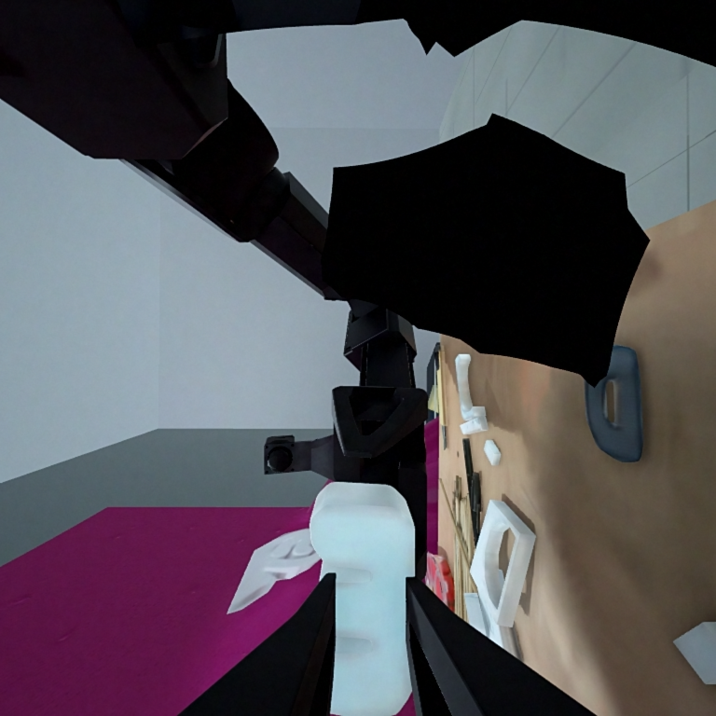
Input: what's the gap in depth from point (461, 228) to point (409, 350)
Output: 41.7 cm
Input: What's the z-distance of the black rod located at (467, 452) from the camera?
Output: 37.2 cm
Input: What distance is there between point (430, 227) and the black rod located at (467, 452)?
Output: 40.4 cm
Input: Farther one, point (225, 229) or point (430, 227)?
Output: point (225, 229)
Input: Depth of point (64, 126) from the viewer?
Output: 18.9 cm
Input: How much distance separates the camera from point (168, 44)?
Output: 15.1 cm
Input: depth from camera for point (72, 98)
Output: 16.7 cm
